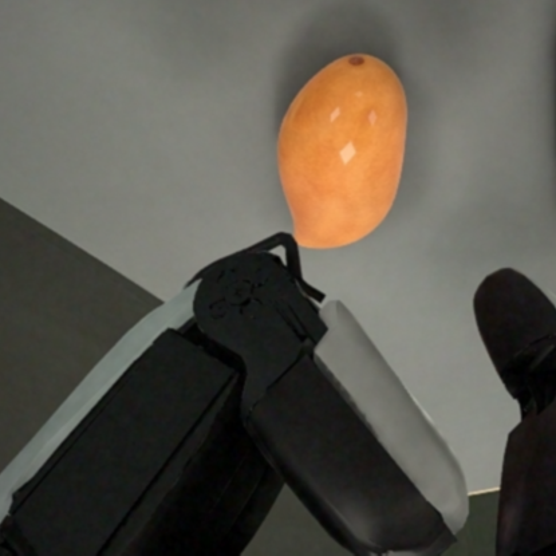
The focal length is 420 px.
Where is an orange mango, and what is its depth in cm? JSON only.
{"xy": [357, 130], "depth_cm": 18.2}
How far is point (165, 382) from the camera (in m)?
0.062
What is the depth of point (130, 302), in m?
0.571
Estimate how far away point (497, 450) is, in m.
0.597
